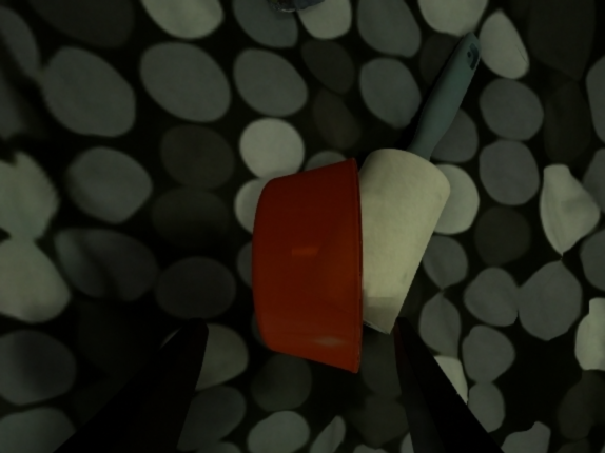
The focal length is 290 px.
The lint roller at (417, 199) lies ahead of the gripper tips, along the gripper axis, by 76 millimetres.
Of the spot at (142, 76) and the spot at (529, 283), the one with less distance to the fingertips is the spot at (142, 76).
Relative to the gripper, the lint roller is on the right.
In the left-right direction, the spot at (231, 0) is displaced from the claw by 48 millimetres to the left.
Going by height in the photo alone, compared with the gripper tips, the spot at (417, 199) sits higher.
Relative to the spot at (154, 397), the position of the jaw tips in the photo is higher.
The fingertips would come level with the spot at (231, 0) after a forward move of 160 millimetres.
